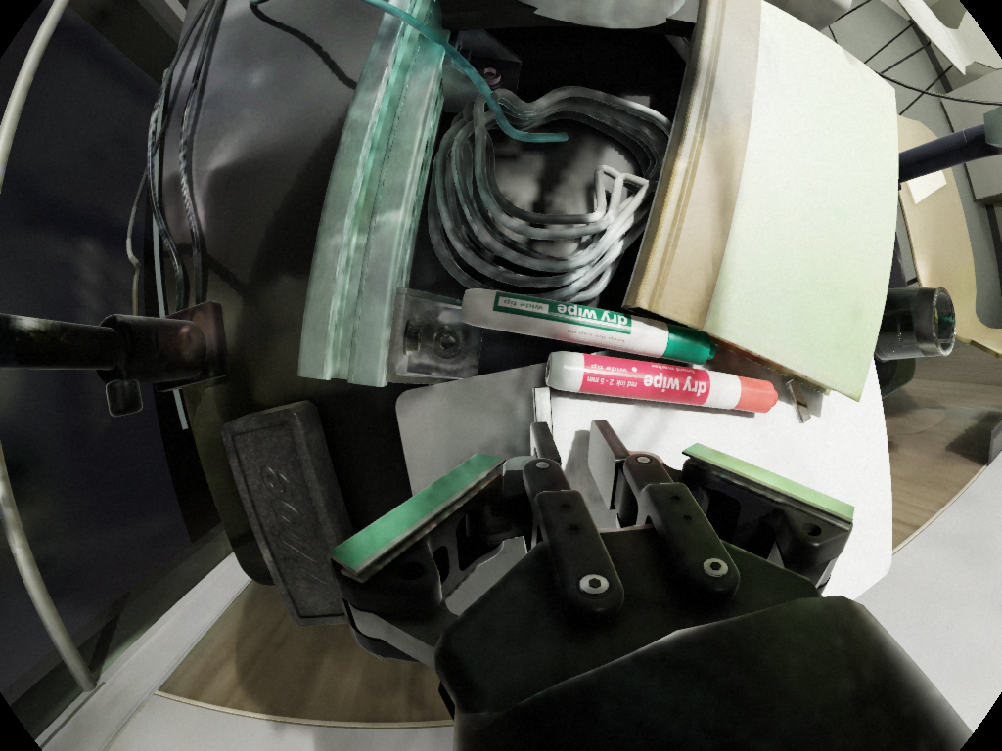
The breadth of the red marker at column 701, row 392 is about 1.7 cm.
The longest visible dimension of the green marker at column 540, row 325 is 9.3 cm.
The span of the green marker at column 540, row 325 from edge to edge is 1.6 cm.
